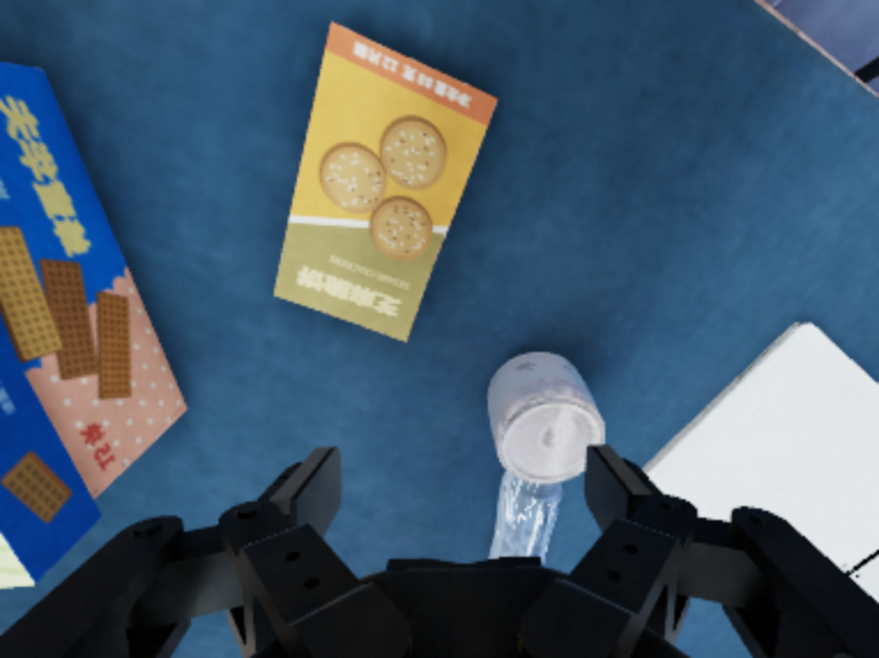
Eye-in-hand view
Depth to the round container at column 551, row 440, please. I need it in cm. Roughly is fine. 27 cm
Where does the round container at column 551, row 440 sit, left or right, with respect to the gripper? right
Across and up/down, how far is the point at column 742, row 274 from where the TCP is pointing, in cm? Roughly is fine. right 20 cm and up 7 cm
how far ahead of the gripper tips is the point at column 360, row 111 along its axis
I need it in cm. Roughly is fine. 9 cm
